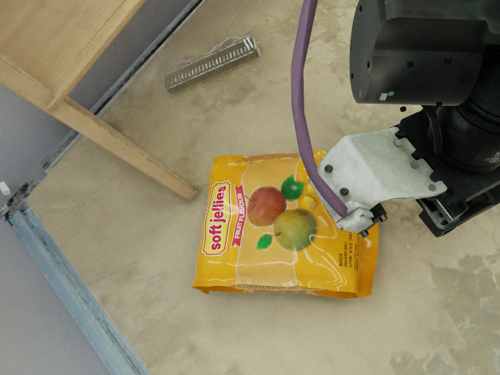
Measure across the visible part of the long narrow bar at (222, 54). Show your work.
Physical size ~ 13.2 cm
Endpoints: (163, 80), (255, 41)
Size in the image = sqrt((255 - 163)**2 + (80 - 41)**2) = 100 px
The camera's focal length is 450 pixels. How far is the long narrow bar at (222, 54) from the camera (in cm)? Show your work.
Depth = focal length * physical size / size in the image = 450 * 13.2 / 100 = 59.4 cm
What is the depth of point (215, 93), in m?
0.569
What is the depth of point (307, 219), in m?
0.382
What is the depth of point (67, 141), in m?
0.649
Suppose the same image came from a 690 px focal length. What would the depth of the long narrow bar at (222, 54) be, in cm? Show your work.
Depth = focal length * physical size / size in the image = 690 * 13.2 / 100 = 91.1 cm
